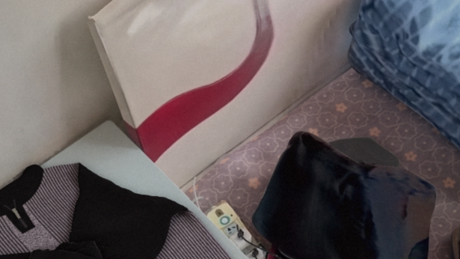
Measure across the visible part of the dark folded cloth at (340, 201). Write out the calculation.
Actual span ~ 32.9 cm
Edges: (273, 172), (429, 241)
Span in pixels = sqrt((429 - 273)**2 + (241 - 172)**2) = 171 px
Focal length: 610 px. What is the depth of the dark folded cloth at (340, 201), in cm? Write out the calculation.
Depth = focal length * actual span / span in pixels = 610 * 32.9 / 171 = 117.4 cm
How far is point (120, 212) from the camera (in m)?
1.10
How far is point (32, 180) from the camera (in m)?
1.16
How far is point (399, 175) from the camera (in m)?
1.23
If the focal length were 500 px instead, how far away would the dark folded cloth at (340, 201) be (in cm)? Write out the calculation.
Depth = focal length * actual span / span in pixels = 500 * 32.9 / 171 = 96.2 cm
